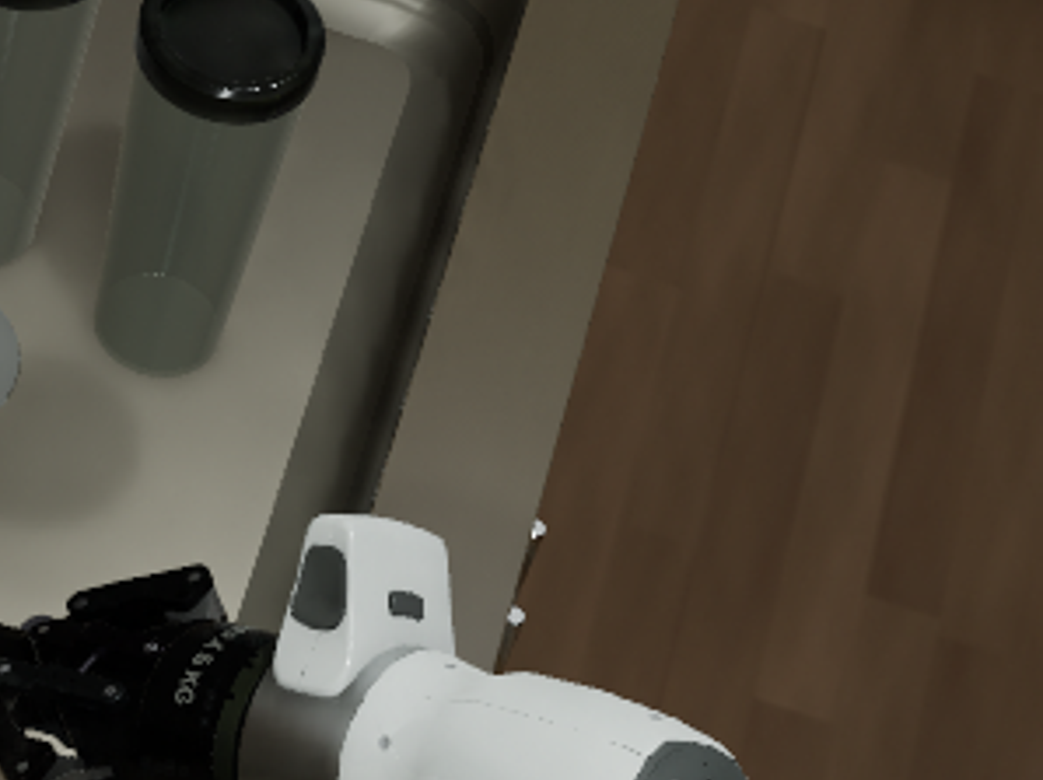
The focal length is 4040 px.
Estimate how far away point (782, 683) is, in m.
3.019
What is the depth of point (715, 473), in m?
3.118
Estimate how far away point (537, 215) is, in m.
2.030
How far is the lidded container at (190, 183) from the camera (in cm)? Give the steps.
True size ≈ 8.3 cm
Edges: (119, 145), (272, 188)
Size in the image = √((272 - 119)² + (188 - 145)²) = 159 px
Distance = focal length × true size / size in the image = 4040 × 8.3 / 159 = 210.9 cm
